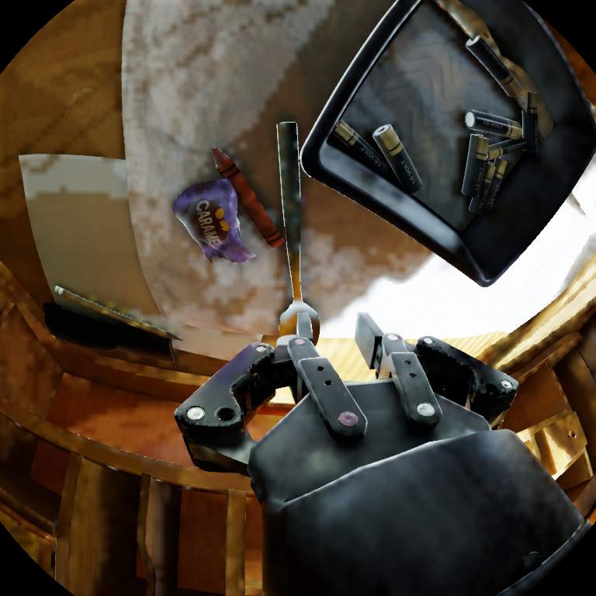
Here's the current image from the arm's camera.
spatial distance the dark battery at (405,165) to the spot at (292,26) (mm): 111
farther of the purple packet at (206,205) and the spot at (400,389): purple packet at (206,205)
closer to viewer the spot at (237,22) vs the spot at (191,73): spot at (237,22)
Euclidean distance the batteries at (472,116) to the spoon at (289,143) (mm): 124
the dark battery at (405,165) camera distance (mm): 136
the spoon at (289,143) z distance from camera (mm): 140
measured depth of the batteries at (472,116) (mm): 110
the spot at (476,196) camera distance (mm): 146
